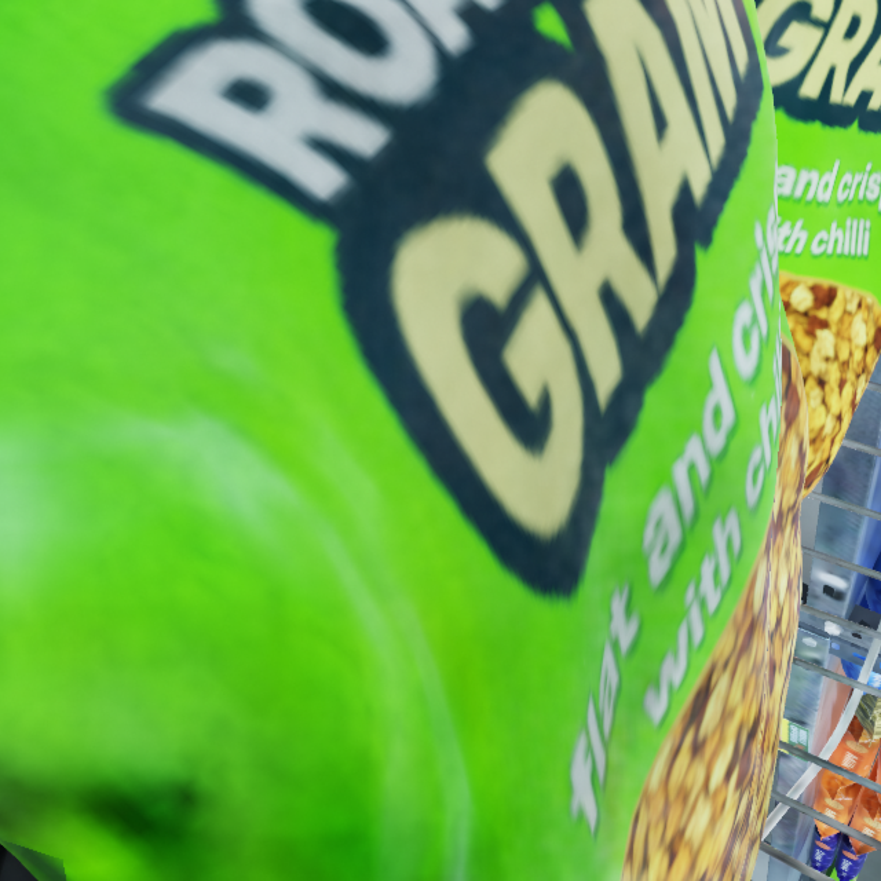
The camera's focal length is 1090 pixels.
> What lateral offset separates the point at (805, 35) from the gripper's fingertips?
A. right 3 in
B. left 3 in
A. right 3 in
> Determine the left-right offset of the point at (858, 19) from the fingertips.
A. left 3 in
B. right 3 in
B. right 3 in
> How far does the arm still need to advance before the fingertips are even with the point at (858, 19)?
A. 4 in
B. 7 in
B. 7 in
